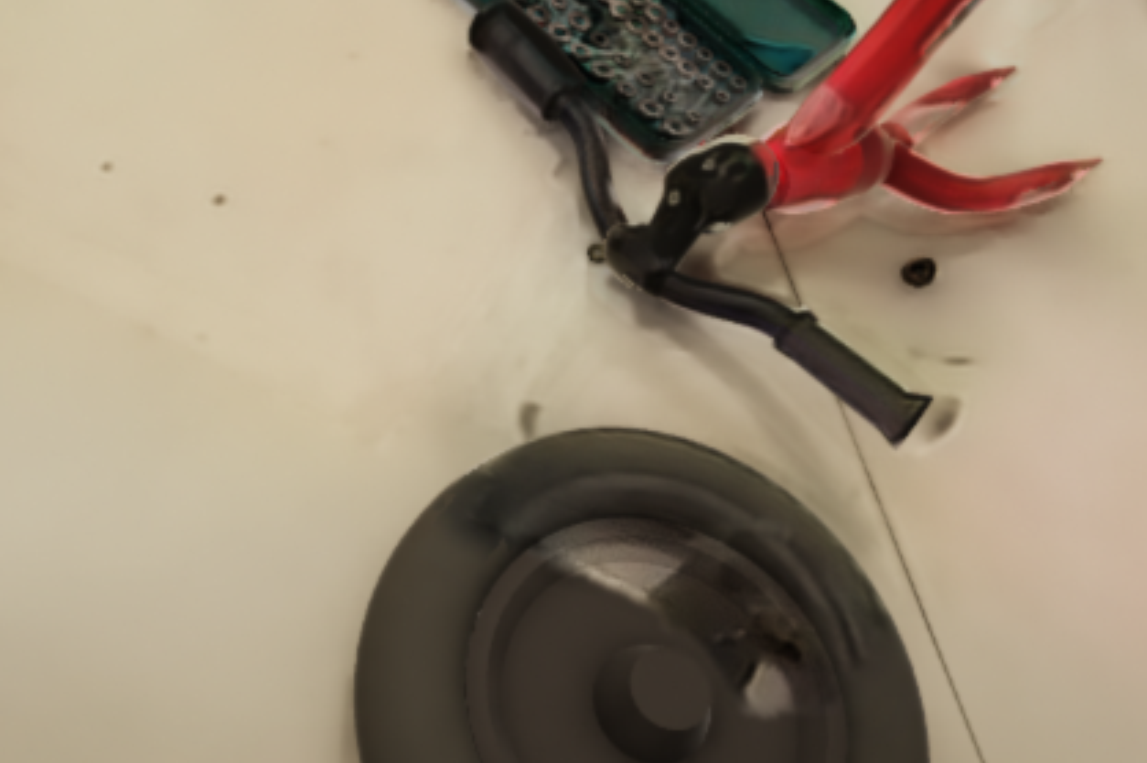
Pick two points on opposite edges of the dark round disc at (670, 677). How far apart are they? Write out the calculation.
True span ≈ 28.0 cm
Endpoints: (353, 677), (916, 677)
Span in the image = 916 - 353 = 563 px
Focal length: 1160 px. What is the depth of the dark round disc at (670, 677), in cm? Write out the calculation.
Depth = focal length × true span / span in the image = 1160 × 28.0 / 563 = 57.7 cm
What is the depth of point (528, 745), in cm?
54.6
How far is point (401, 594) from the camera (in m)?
0.55
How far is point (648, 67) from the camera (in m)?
0.81
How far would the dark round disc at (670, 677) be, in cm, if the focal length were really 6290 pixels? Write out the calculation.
Depth = focal length × true span / span in the image = 6290 × 28.0 / 563 = 312.8 cm
